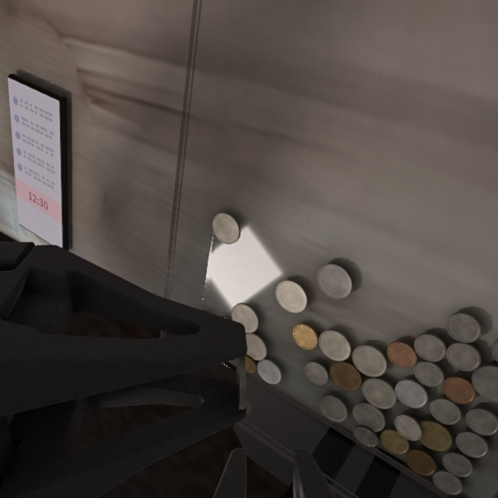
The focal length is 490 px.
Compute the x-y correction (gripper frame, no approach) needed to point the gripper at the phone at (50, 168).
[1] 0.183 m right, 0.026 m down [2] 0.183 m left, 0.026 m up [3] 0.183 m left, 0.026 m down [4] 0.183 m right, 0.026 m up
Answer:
3
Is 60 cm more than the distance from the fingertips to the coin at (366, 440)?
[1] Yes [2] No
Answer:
1
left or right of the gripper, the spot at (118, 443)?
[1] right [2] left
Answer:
2
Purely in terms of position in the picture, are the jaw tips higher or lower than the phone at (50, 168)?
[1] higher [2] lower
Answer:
2
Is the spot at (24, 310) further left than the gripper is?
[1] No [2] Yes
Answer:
2
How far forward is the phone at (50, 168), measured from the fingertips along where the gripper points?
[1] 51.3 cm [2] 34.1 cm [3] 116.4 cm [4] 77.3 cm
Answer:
2
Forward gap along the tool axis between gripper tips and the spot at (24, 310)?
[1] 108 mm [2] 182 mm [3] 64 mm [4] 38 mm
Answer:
4
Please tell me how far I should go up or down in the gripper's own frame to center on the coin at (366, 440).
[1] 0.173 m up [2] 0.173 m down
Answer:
2
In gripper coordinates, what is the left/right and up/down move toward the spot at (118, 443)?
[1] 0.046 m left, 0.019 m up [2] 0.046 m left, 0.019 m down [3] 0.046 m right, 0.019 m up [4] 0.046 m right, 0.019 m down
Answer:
2
